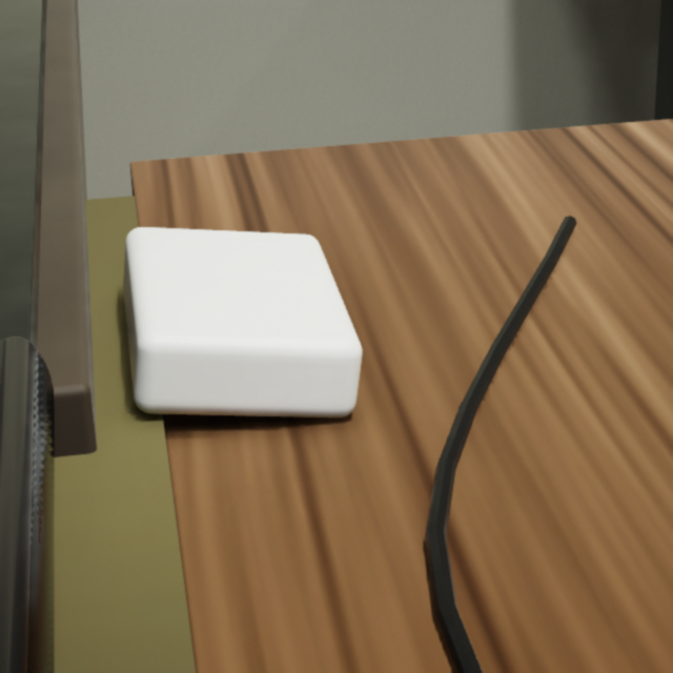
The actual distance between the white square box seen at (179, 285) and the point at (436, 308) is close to 7.7 centimeters.
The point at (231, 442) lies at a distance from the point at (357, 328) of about 6.4 centimeters.
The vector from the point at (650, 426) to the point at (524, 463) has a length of 3.3 centimeters.
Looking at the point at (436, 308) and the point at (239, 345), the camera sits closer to the point at (239, 345).
